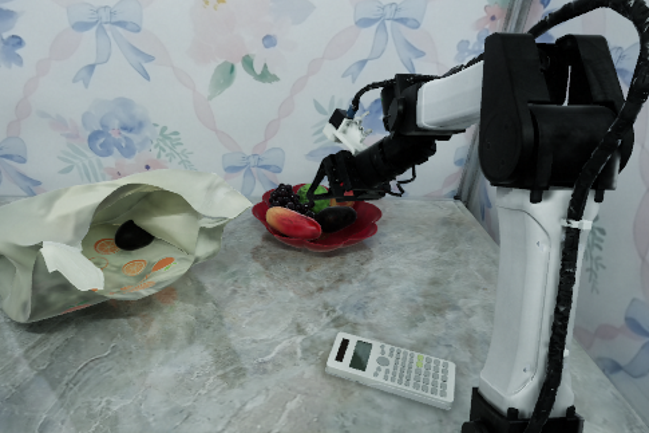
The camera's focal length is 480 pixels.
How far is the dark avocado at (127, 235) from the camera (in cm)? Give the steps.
True span: about 5.8 cm
Opposite edges: (117, 228), (144, 247)
Span in pixels = sqrt((144 - 117)^2 + (247 - 228)^2) = 33 px
Distance from the camera = focal length * true span / span in pixels = 480 * 5.8 / 33 = 84.4 cm
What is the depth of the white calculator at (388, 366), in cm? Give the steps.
True span: about 16.5 cm
Opposite edges: (332, 350), (454, 387)
Span in pixels = sqrt((454 - 332)^2 + (387 - 350)^2) = 127 px
Distance from the camera = focal length * true span / span in pixels = 480 * 16.5 / 127 = 62.4 cm
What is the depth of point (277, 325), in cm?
74.2
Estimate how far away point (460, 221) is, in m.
1.045
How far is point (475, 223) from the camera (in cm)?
104.4
